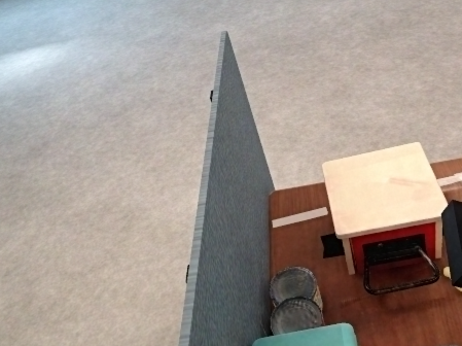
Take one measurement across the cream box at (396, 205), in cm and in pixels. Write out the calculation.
Actual size ≈ 15.2 cm
Edge pixels: (332, 218), (444, 197)
Apparent size = √((444 - 332)² + (218 - 197)²) = 114 px
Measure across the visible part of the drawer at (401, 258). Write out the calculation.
Actual size ≈ 11.3 cm
Edge pixels: (356, 267), (435, 253)
Apparent size = √((435 - 356)² + (267 - 253)²) = 80 px
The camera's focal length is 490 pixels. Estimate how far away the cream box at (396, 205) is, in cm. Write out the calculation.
Depth = focal length · actual size / apparent size = 490 · 15.2 / 114 = 65.3 cm
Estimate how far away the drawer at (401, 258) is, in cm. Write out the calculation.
Depth = focal length · actual size / apparent size = 490 · 11.3 / 80 = 69.2 cm
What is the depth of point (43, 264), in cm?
180.3
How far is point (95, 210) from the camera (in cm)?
197.0
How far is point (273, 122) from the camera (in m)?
2.183
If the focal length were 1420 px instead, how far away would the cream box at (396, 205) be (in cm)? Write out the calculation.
Depth = focal length · actual size / apparent size = 1420 · 15.2 / 114 = 189.3 cm
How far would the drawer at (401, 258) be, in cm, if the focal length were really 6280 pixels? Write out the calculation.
Depth = focal length · actual size / apparent size = 6280 · 11.3 / 80 = 887.0 cm
